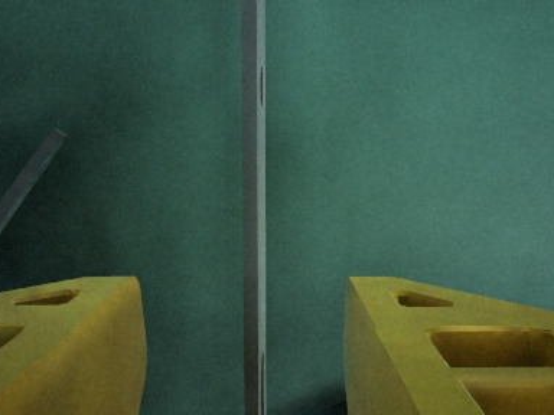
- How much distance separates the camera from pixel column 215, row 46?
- Approx. 4.3 inches.
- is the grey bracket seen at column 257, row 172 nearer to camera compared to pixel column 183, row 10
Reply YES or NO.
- YES.
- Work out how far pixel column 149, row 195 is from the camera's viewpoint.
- Approx. 4.6 inches.
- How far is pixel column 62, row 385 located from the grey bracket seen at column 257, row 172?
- Approx. 1.3 inches.
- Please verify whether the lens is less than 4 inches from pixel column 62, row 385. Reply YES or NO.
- YES.
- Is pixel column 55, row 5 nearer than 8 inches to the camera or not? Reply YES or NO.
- YES.
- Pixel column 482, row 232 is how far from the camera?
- Approx. 4.6 inches.
